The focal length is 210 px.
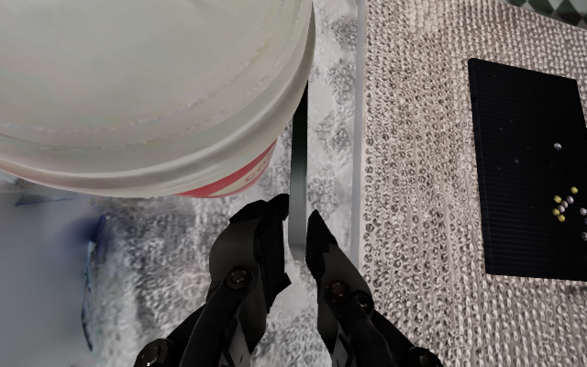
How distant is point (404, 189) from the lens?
16.0 centimetres

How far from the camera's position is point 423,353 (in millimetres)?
67

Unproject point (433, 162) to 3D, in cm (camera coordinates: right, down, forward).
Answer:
(10.9, -1.6, 16.8)

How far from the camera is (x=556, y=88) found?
0.639 feet

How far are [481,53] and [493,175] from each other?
0.12 meters

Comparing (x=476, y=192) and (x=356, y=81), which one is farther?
(x=356, y=81)

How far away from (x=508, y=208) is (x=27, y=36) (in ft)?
0.82

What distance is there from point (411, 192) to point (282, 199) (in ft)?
0.37

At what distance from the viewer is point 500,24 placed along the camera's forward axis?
0.21m

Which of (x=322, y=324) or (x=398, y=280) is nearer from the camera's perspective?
(x=322, y=324)

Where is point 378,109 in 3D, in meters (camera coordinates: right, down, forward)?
(0.067, -0.058, 0.170)

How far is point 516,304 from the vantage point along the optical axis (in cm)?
15.5

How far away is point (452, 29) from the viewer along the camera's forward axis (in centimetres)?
19.7

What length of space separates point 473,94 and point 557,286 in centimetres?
16.2

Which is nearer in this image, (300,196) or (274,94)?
(274,94)

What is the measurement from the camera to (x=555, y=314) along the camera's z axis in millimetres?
159

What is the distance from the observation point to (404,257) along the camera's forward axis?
0.15 metres

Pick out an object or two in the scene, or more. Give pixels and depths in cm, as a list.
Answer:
- black rectangular board (528, 123): 18.3 cm
- black phone (300, 121): 9.8 cm
